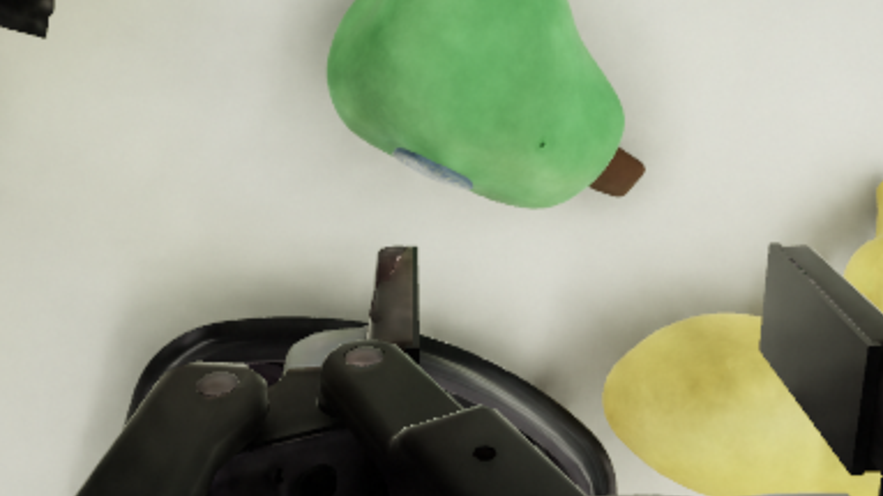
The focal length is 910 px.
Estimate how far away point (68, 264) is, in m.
0.291
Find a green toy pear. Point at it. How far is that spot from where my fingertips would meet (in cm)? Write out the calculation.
Where the fingertips would meet: at (584, 281), depth ≈ 17.1 cm
Green toy pear: at (443, 58), depth ≈ 21.3 cm
Forward = object depth − fingertip depth = 21.3 − 17.1 = 4.2 cm
Right of the fingertips ≈ -2.5 cm
Down from the fingertips ≈ -4.5 cm
Distance = √(forward² + right² + down²) = √(4.2² + (-2.5)² + (-4.5)²) = 6.6 cm
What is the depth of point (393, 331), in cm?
13.1
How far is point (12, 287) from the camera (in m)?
0.293
